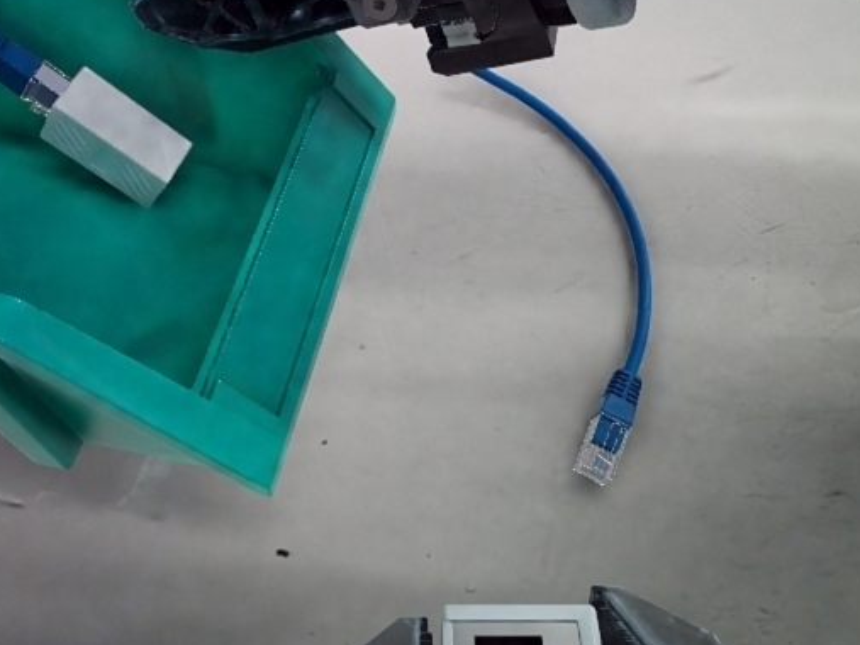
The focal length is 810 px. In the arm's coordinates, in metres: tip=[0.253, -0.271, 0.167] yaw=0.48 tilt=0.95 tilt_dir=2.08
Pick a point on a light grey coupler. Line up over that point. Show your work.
Light grey coupler: pixel (126, 141)
Where the gripper would land: below the picture
Error right in the picture ≈ -0.095 m
Error up in the picture ≈ 0.147 m
Picture right, in the arm's axes = (cos(yaw), sin(yaw)) = (cos(0.48), sin(0.48)) = (0.887, 0.462)
Picture up, in the arm's axes = (-sin(yaw), cos(yaw)) = (-0.462, 0.887)
Move = error right * picture right + error up * picture up = -0.095 * (0.887, 0.462) + 0.147 * (-0.462, 0.887) = (-0.152, 0.086) m
Goal = tip + move = (0.253, -0.271) + (-0.152, 0.086) = (0.101, -0.185) m
Length of the move = sqrt((-0.152)^2 + 0.086^2) = 0.175 m
Lined up before moving (within 0.02 m)? 0.175 >= 0.02, so no
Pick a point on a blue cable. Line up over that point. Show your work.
Blue cable: pixel (43, 85)
Where the gripper would land: below the picture
Error right in the picture ≈ -0.115 m
Error up in the picture ≈ 0.156 m
Picture right, in the arm's axes = (cos(yaw), sin(yaw)) = (cos(0.48), sin(0.48)) = (0.887, 0.462)
Picture up, in the arm's axes = (-sin(yaw), cos(yaw)) = (-0.462, 0.887)
Move = error right * picture right + error up * picture up = -0.115 * (0.887, 0.462) + 0.156 * (-0.462, 0.887) = (-0.174, 0.085) m
Goal = tip + move = (0.253, -0.271) + (-0.174, 0.085) = (0.079, -0.186) m
Length of the move = sqrt((-0.174)^2 + 0.085^2) = 0.194 m
Lined up before moving (within 0.02 m)? 0.194 >= 0.02, so no
